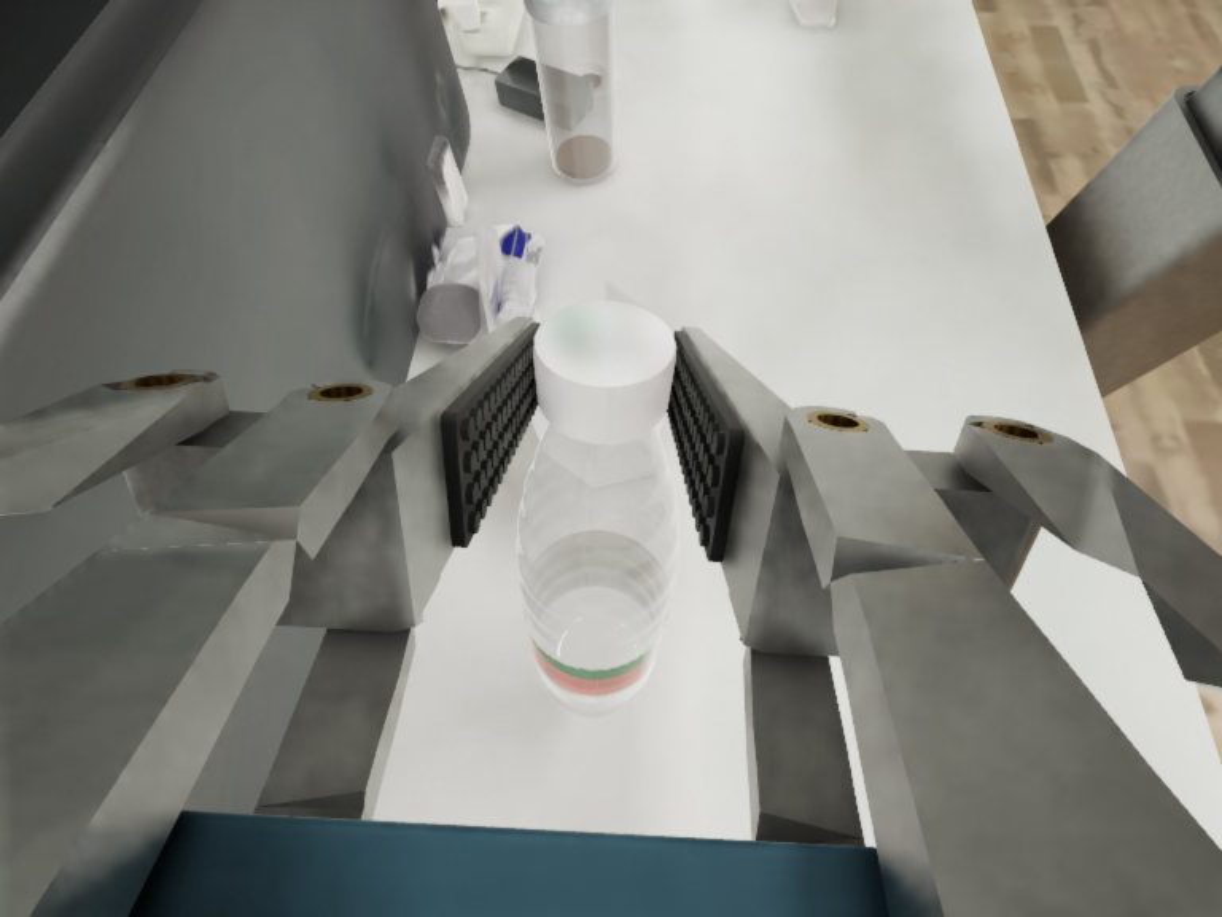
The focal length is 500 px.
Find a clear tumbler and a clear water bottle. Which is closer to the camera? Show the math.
Clear tumbler: at (591, 118), depth ≈ 46.8 cm
Clear water bottle: at (622, 492), depth ≈ 13.2 cm
Depths: 13.2 < 46.8
Closer: clear water bottle
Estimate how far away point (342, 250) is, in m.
0.337
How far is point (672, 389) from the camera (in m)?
0.119
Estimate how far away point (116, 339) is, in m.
0.198
